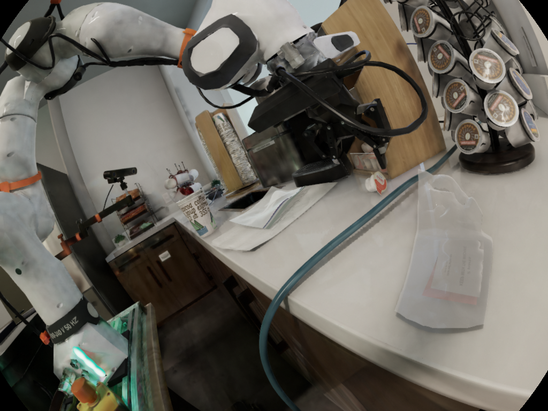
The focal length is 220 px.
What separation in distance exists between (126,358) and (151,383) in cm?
7.2

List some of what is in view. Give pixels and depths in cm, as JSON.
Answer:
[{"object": "creamer cup", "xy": [380, 185], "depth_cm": 33.4}, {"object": "clear packet", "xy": [450, 298], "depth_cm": 10.2}]

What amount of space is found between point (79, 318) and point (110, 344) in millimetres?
78

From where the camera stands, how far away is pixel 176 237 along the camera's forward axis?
1.863m

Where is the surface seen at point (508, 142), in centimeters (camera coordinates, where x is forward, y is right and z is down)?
(19.7, 37.6, -10.1)

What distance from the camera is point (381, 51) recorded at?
12.39 inches

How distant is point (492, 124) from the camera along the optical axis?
172 mm

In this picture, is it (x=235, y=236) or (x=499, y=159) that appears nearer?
(x=499, y=159)

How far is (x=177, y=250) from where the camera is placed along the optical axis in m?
1.864

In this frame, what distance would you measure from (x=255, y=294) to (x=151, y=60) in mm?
494

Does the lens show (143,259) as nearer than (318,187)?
No

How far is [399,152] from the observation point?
14.12 inches

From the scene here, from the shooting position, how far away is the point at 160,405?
0.692 ft

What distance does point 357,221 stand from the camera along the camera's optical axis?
229 millimetres

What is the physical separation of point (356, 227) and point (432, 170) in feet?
0.587

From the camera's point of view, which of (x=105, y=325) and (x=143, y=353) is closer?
(x=105, y=325)

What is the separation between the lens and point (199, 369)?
112.0 cm

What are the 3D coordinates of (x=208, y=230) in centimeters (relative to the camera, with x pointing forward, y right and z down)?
(59.6, -18.4, 7.0)
